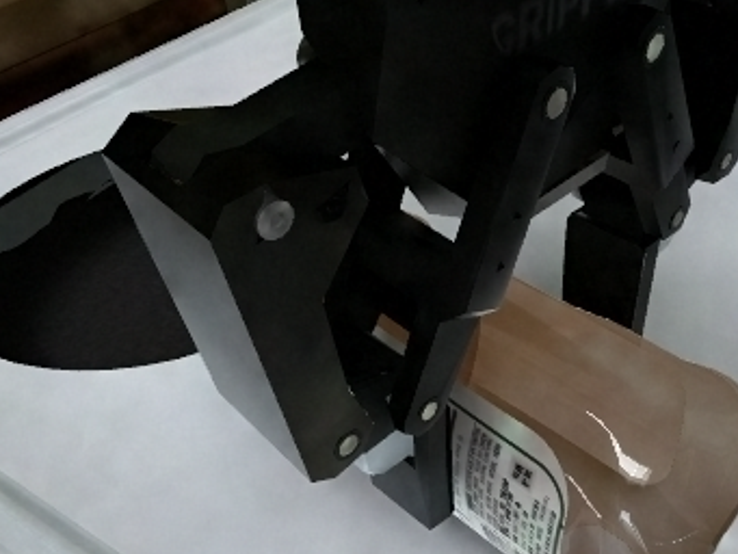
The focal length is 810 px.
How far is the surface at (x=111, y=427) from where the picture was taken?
26.5 centimetres
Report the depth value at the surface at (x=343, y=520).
22.8 centimetres
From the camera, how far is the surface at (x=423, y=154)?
11.8 centimetres
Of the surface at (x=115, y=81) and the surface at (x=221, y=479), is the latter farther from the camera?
nope
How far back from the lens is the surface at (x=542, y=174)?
12.6 centimetres
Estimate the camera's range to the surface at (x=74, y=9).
68.6 centimetres
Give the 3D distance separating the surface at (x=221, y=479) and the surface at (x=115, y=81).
31.1 centimetres
